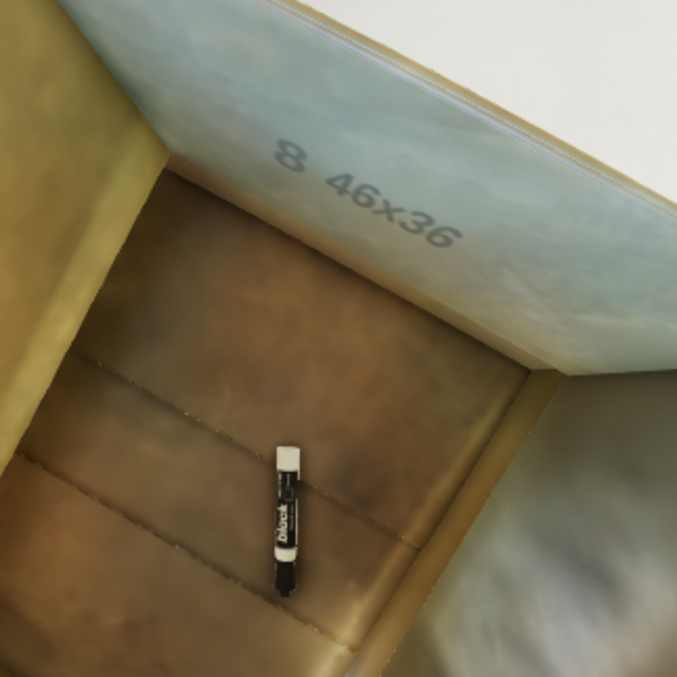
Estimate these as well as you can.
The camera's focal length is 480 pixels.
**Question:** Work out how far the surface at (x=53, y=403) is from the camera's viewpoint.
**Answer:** 0.389 m.

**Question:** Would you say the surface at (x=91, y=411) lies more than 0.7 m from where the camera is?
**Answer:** No.

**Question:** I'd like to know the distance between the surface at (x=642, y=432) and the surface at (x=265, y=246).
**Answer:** 0.289 m.

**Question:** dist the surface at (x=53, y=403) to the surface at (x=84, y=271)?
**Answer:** 0.159 m.

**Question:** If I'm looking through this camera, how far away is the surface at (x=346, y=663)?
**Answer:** 0.383 m.

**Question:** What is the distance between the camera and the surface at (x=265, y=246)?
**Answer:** 0.410 m.

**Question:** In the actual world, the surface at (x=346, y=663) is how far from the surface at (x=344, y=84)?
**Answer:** 0.414 m.

